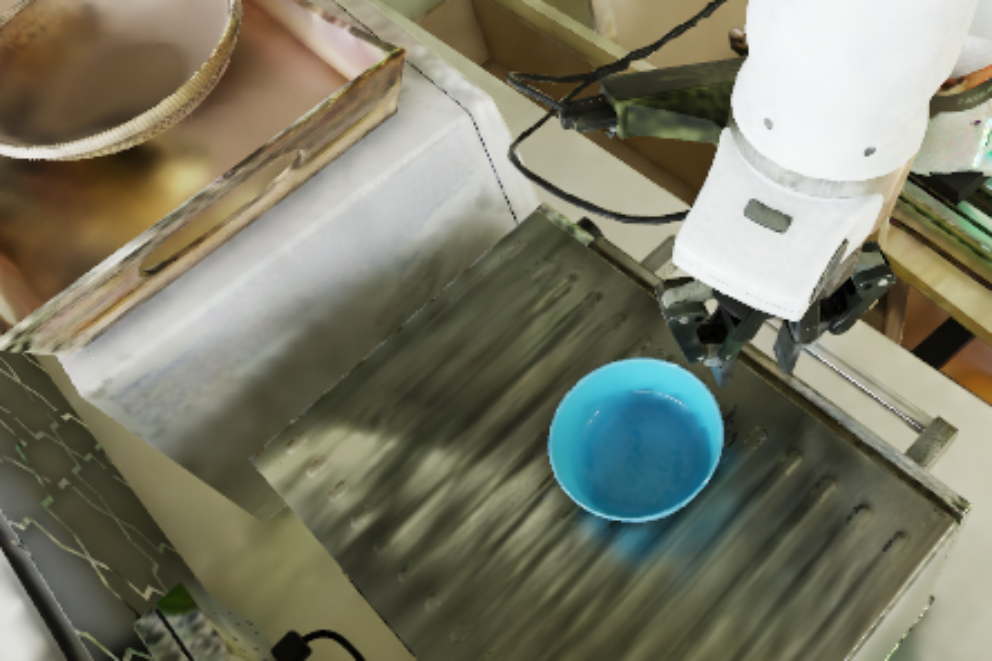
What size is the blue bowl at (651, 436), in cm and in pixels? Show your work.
Physical size ≈ 11.7 cm
Opposite edges: (550, 439), (723, 439)
Size in pixels = 723 - 550 = 173 px
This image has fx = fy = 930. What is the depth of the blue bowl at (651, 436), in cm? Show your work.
Depth = focal length * physical size / size in pixels = 930 * 11.7 / 173 = 62.9 cm
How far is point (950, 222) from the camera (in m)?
1.158
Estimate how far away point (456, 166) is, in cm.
81.4
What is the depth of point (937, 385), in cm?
92.3
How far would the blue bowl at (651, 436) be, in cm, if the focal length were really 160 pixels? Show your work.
Depth = focal length * physical size / size in pixels = 160 * 11.7 / 173 = 10.8 cm
